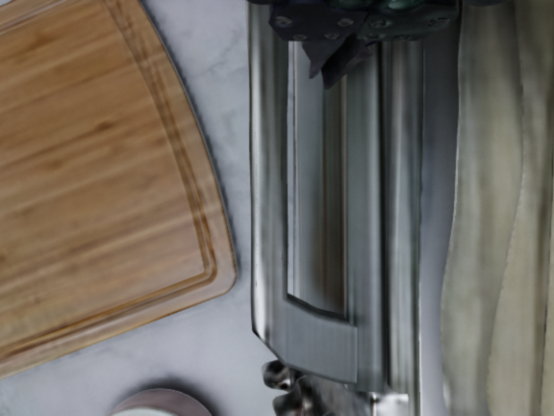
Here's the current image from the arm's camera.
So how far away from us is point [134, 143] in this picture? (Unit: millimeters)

400 millimeters

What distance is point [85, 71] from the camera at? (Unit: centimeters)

40 centimeters

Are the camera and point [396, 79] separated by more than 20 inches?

no

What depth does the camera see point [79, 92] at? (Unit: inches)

16 inches

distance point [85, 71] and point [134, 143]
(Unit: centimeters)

7 centimeters

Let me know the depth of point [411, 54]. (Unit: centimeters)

21 centimeters

